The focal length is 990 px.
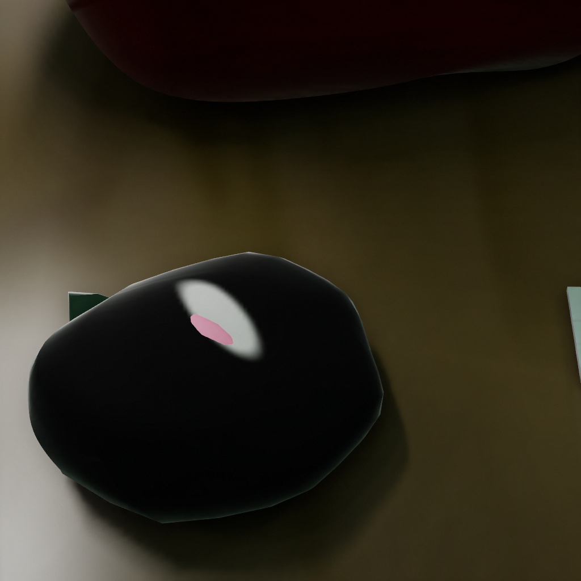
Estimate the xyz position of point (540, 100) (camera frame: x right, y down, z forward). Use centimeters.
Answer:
(11.1, -8.4, 43.8)

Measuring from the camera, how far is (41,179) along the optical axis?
1.386 feet

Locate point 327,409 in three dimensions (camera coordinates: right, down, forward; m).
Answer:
(0.011, 0.037, 0.306)

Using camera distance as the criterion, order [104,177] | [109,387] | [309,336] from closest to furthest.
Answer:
[109,387], [309,336], [104,177]

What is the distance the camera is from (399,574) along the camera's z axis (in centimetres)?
30.1

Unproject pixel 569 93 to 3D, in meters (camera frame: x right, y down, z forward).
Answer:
(0.125, -0.088, 0.440)

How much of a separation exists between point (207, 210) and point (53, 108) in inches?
4.03

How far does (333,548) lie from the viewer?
0.308 metres

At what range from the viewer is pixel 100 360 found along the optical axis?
29.8cm

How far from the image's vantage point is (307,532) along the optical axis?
312 millimetres

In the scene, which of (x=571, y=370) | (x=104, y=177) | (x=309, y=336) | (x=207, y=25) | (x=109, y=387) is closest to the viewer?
(x=109, y=387)

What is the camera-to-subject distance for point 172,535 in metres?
0.313

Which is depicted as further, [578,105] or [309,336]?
[578,105]

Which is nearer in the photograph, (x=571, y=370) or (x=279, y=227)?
(x=571, y=370)

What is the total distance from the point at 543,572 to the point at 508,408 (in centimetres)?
5.9

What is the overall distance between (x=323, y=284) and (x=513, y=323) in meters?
0.073

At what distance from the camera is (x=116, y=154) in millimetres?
430

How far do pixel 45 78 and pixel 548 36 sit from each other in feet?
0.757

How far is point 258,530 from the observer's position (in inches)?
12.32

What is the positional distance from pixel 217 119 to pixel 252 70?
0.119ft

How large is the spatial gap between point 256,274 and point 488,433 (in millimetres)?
95

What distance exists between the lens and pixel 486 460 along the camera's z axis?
325 mm
